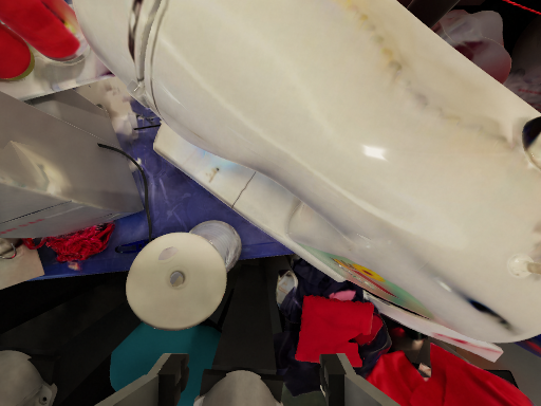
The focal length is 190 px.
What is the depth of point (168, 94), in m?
0.12
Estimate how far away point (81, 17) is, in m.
0.12
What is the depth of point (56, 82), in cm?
24.9
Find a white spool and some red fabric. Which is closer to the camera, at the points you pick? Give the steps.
White spool: pixel (193, 273), depth ~ 23.5 cm
Red fabric: pixel (328, 337), depth ~ 62.2 cm
Comparison: 23.5 < 62.2
Closer: white spool
